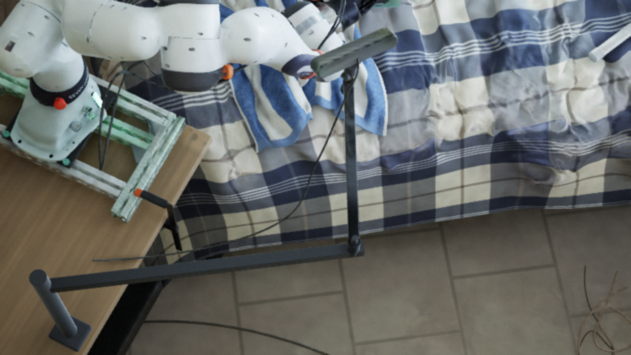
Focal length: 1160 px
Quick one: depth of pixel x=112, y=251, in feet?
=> 8.2 ft.
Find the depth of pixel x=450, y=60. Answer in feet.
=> 9.1 ft.
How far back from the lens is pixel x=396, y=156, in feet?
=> 9.1 ft.
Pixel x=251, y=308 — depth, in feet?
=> 10.6 ft.
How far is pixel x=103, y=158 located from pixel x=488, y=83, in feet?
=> 3.0 ft.
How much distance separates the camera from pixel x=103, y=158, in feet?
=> 8.2 ft.
